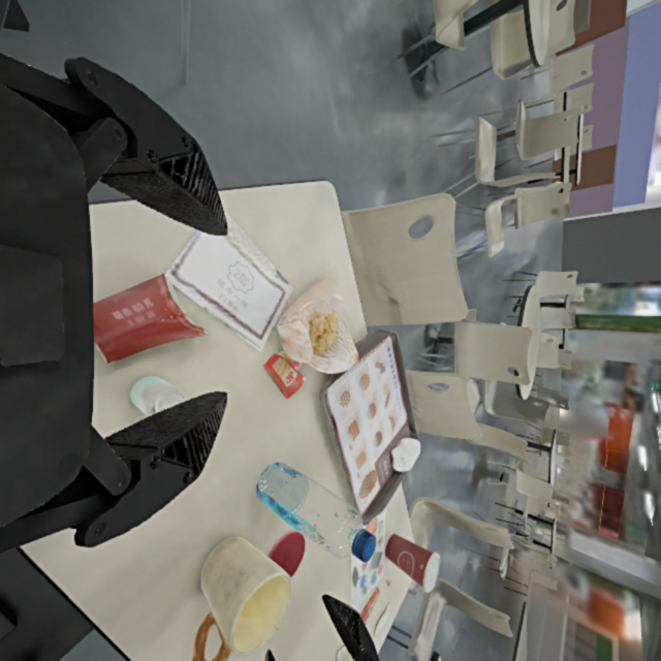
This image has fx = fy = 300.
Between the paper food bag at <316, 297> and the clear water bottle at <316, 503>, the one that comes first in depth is the clear water bottle.
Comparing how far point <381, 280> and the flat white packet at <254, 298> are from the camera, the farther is point <381, 280>.
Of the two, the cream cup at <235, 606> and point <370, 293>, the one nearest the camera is the cream cup at <235, 606>.
